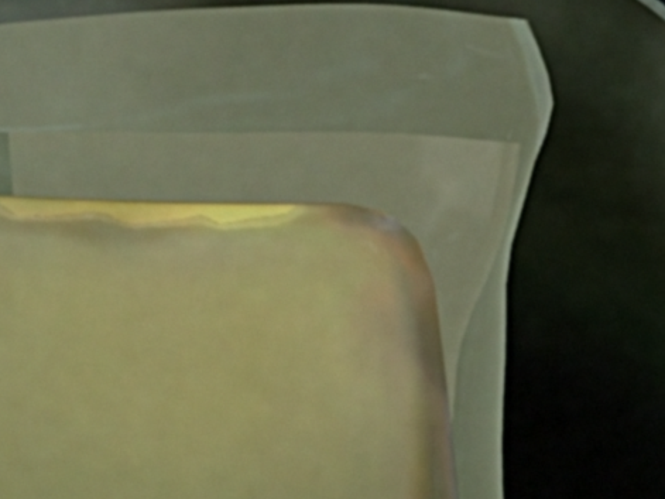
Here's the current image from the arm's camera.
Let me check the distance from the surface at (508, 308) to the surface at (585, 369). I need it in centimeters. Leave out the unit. 2.1
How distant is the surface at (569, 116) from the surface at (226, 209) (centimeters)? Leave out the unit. 11.8
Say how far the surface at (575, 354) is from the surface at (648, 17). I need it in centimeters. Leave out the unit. 8.1
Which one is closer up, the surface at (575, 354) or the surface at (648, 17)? surface at (648, 17)
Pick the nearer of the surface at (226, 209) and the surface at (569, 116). surface at (226, 209)
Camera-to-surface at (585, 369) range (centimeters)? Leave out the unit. 25.7
